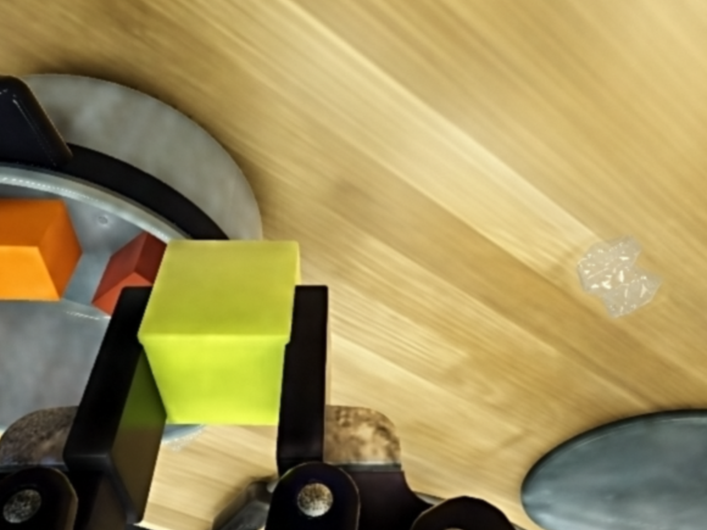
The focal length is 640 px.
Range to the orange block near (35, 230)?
Around 21.8 cm
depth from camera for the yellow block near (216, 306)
Around 11.4 cm
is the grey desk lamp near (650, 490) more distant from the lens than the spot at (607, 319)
Yes
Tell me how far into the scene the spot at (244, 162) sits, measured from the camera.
Around 22.3 cm
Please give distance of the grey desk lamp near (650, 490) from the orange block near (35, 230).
Around 33.7 cm
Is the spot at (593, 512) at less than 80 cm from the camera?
Yes
